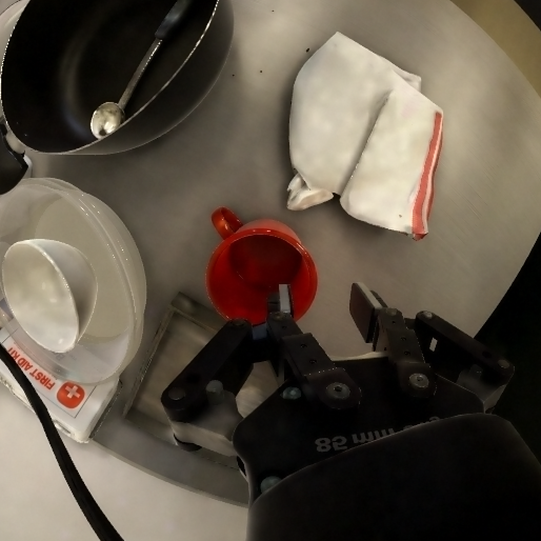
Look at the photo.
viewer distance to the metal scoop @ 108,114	0.230m
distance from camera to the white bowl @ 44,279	0.268m
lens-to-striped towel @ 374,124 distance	0.220m
